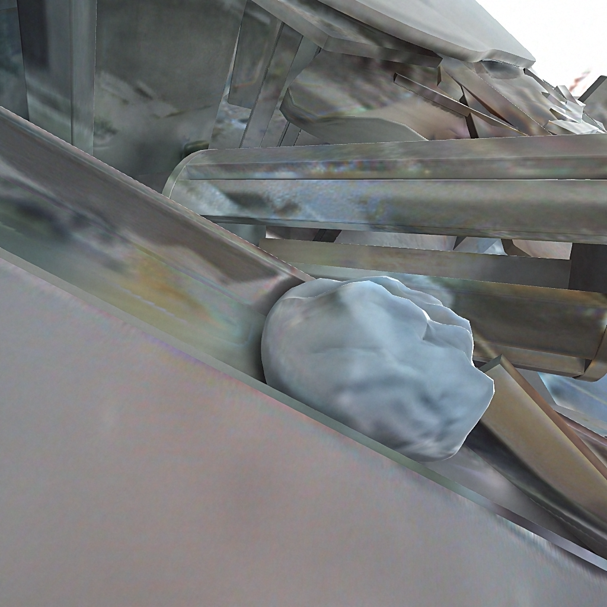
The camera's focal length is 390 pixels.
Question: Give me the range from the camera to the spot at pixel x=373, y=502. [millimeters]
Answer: 216

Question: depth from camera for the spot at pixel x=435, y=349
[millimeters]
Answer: 247

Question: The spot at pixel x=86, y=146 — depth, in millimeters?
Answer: 518

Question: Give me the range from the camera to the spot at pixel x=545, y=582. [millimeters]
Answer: 231

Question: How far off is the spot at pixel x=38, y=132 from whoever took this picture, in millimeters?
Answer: 290

